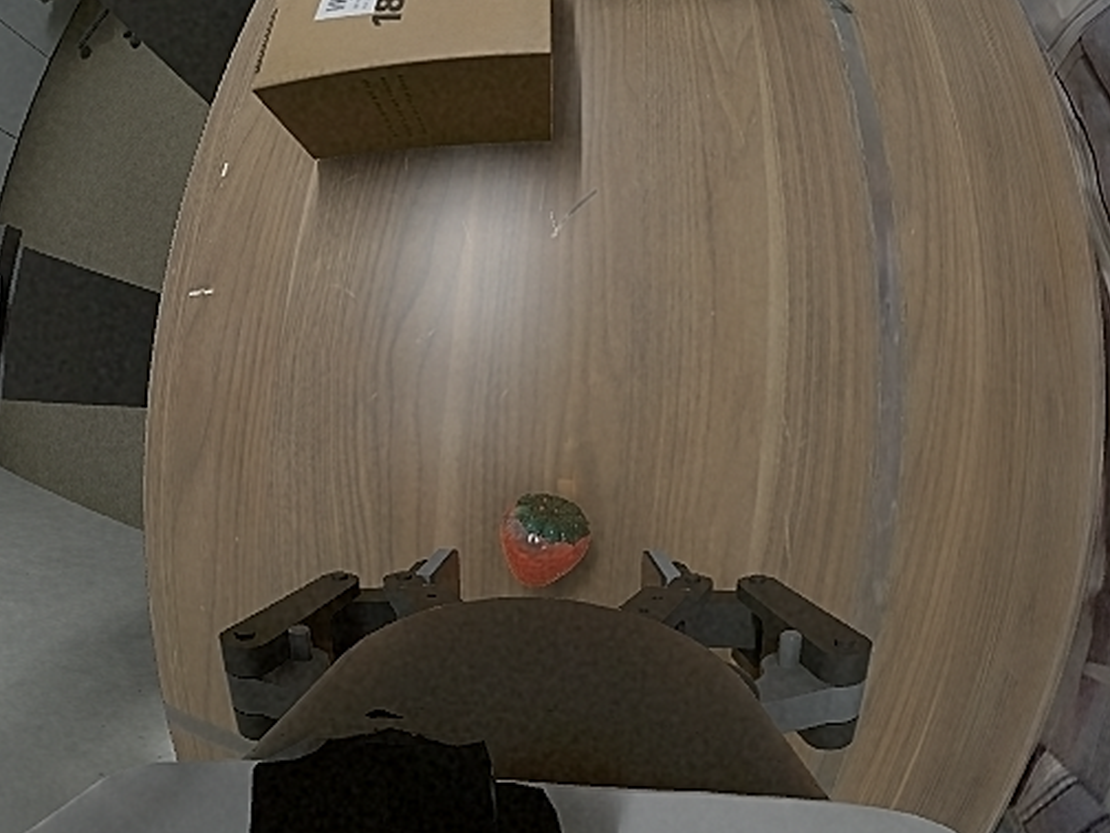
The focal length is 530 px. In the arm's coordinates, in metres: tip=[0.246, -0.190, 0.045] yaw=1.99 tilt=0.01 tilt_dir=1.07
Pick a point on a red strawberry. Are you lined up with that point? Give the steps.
Red strawberry: pixel (545, 536)
Where the gripper would land: (551, 547)
Error right in the picture ≈ -0.003 m
Error up in the picture ≈ 0.006 m
Picture right, in the arm's axes = (cos(yaw), sin(yaw)) = (cos(1.99), sin(1.99)) = (-0.407, 0.913)
Picture up, in the arm's axes = (-sin(yaw), cos(yaw)) = (-0.913, -0.407)
Move = error right × picture right + error up × picture up = -0.003 × (-0.407, 0.913) + 0.006 × (-0.913, -0.407) = (-0.004, -0.005) m
New position = tip + move = (0.246, -0.190) + (-0.004, -0.005) = (0.242, -0.195) m
Length of the move = √((-0.004)² + (-0.005)²) = 0.006 m
Lined up (within 0.02 m)? 0.006 < 0.02, so yes
